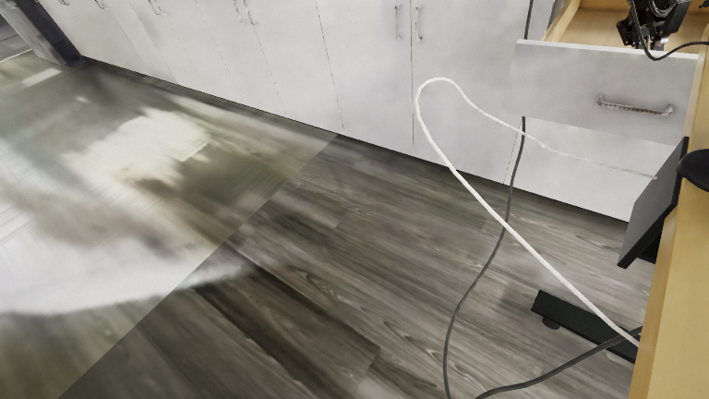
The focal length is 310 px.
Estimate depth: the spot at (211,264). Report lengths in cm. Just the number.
138
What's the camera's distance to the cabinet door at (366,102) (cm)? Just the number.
145
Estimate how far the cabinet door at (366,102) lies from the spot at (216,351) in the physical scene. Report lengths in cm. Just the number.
119
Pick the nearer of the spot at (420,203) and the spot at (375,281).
spot at (375,281)
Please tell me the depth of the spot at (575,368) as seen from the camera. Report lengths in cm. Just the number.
91
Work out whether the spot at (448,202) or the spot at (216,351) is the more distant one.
spot at (448,202)
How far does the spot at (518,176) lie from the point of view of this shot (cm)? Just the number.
124
